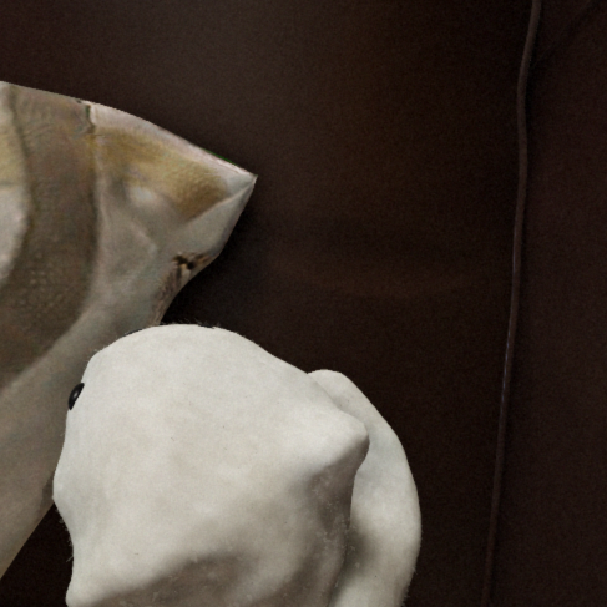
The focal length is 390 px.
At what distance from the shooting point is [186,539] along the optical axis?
2.32 inches

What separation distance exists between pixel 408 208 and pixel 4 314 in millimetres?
158

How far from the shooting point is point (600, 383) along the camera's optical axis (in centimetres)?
14.2

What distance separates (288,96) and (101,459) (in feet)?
0.522

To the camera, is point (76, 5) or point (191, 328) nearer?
point (191, 328)

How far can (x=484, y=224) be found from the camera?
0.649ft

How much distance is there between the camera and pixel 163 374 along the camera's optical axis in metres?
0.076

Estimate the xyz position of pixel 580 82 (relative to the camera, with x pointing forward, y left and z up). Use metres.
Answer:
(0.175, -0.102, 0.079)

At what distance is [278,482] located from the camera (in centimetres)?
7.0

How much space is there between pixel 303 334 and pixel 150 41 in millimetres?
134

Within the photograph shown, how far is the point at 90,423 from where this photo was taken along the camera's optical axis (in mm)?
75

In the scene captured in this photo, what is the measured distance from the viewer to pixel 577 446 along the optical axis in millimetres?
148

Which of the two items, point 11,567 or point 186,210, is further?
point 11,567

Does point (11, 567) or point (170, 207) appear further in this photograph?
point (11, 567)

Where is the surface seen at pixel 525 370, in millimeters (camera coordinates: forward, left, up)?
(197, -106, -35)

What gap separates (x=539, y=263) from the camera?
0.193m

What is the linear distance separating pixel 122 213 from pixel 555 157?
0.575 feet
